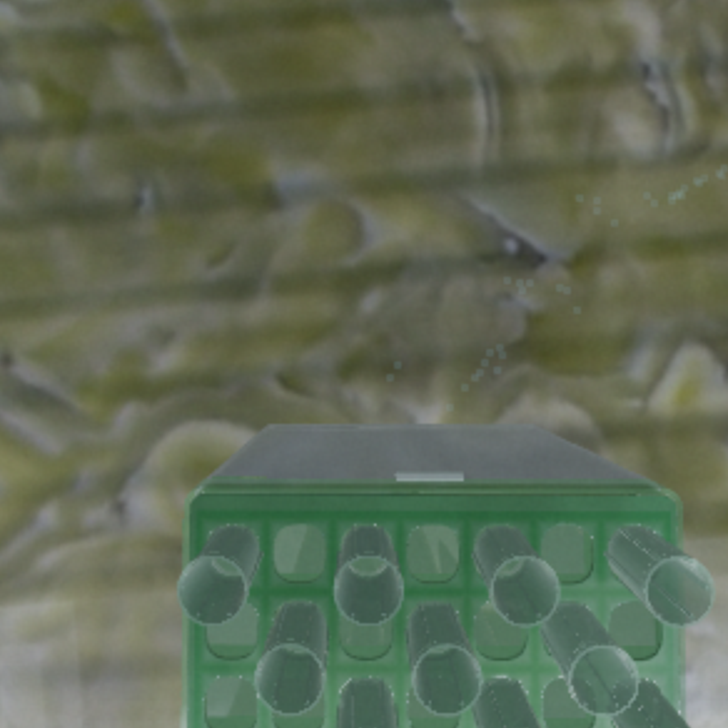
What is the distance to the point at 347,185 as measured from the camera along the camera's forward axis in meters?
0.298

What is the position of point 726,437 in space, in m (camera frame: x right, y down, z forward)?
(0.159, 0.031, 0.306)

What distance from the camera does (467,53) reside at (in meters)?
0.295

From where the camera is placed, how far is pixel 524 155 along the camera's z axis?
0.977 ft

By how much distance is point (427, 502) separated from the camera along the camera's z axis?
17.3cm

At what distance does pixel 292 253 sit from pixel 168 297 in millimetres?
59

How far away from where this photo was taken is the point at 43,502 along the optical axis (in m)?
0.306

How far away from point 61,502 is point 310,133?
19.6 centimetres

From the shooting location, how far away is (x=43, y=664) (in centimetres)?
31.0

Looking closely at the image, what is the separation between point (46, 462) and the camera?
30.4 cm

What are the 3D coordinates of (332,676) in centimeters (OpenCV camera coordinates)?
(-0.8, 7.5, 17.6)

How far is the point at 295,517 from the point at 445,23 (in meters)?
0.232

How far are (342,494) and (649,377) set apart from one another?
0.614 ft

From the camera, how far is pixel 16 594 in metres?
0.308

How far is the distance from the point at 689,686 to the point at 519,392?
0.478 ft

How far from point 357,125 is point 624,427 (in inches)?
7.01

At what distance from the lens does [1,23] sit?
0.960 feet

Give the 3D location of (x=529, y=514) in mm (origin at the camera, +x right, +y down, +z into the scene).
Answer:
(41, 36, 173)
